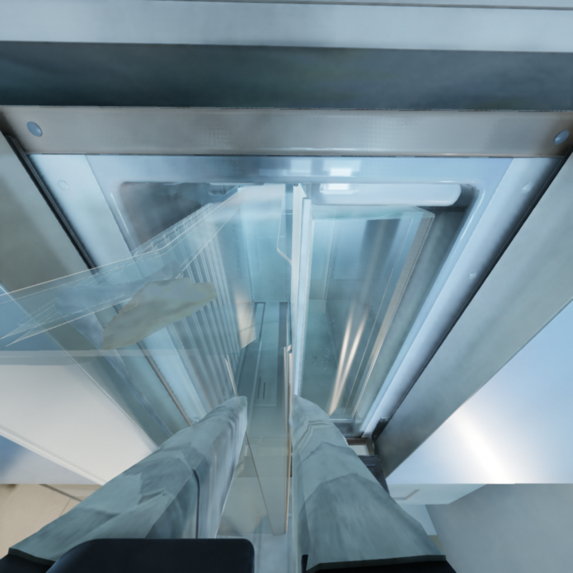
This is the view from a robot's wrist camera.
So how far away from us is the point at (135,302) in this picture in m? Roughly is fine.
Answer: It's roughly 0.08 m from the lens.
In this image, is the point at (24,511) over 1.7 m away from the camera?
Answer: no
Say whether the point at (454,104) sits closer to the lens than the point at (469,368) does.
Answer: no
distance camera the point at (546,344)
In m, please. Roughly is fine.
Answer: 0.16 m, roughly.
